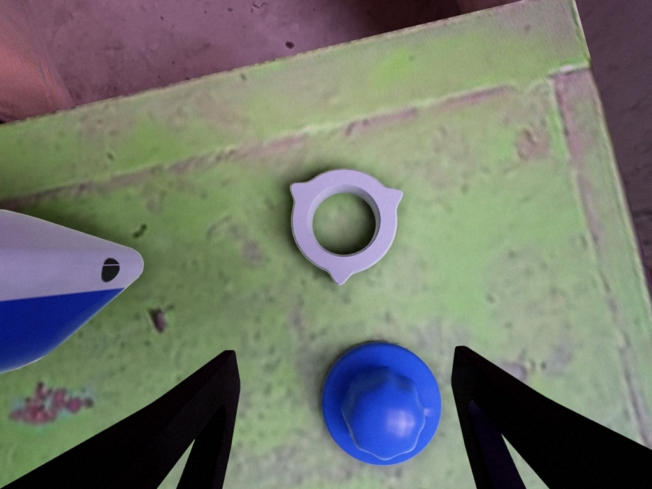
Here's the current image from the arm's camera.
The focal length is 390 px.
- Say whether the arm needs to shift left or right to align with the blue spinner cap.
- Right
- how far to strafe and how far to raise or lower to aim at the spot at pixel [330, 183]
[m]
- 0.005 m left, 0.030 m up
- How far in front of the end effector tip, along its axis, is the blue spinner cap (m)?
- About 0.029 m
- What's the horizontal offset of the spot at pixel [393, 420] from the tool tip in this view (m)?
- 0.021 m right
